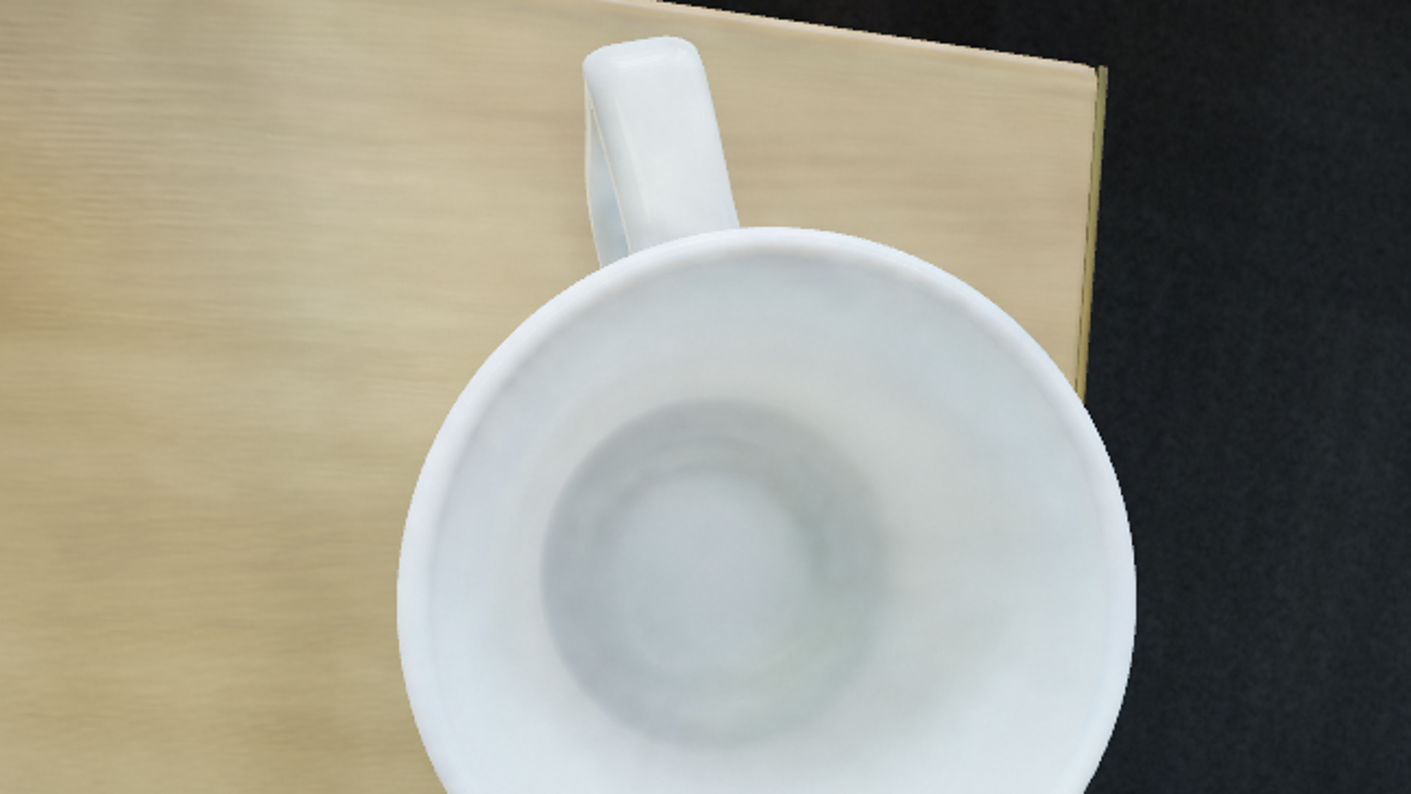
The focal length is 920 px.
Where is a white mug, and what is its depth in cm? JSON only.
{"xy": [733, 579], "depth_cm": 20.0}
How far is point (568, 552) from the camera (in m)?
0.190
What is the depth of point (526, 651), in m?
0.158
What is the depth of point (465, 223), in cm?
19.7
